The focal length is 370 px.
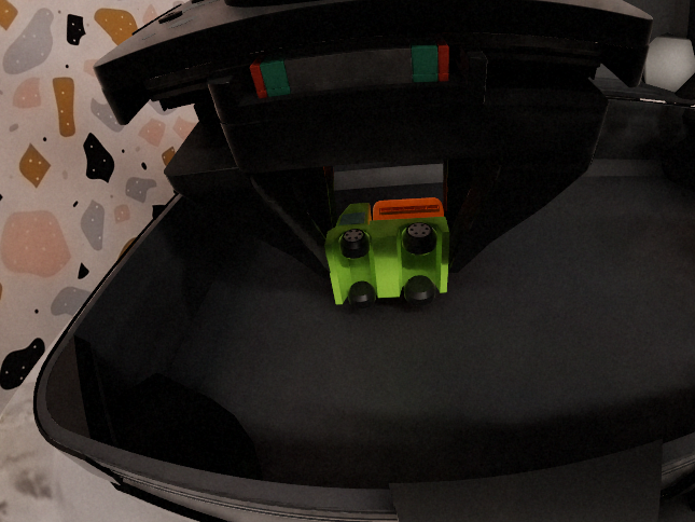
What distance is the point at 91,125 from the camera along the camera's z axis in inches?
9.57

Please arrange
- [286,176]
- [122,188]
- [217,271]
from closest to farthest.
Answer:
[286,176] → [217,271] → [122,188]

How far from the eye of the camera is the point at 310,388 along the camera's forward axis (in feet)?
0.40

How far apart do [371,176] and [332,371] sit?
0.14 metres

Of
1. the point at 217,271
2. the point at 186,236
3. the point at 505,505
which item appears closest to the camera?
the point at 505,505

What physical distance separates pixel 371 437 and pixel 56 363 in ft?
0.30

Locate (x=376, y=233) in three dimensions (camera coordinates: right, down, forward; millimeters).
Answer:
(9, -9, 118)

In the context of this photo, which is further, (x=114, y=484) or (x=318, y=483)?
(x=318, y=483)

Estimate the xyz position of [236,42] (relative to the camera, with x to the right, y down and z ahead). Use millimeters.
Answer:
(-17, -32, 46)

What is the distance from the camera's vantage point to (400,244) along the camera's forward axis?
12.3cm

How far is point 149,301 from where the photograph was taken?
115mm

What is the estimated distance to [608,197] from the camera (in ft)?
0.60

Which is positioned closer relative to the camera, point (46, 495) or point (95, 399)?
point (95, 399)

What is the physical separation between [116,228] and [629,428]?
1.190ft

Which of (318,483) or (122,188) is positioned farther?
(122,188)

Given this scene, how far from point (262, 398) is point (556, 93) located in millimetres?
121

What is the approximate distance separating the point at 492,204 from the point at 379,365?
0.07 meters

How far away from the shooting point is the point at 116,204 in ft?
0.92

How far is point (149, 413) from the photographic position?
9.5 centimetres

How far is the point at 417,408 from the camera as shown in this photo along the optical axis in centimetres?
10.9

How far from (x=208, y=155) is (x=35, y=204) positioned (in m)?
0.24

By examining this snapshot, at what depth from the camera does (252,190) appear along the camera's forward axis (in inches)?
2.79

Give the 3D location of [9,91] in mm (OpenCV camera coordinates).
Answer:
(-243, -115, 162)
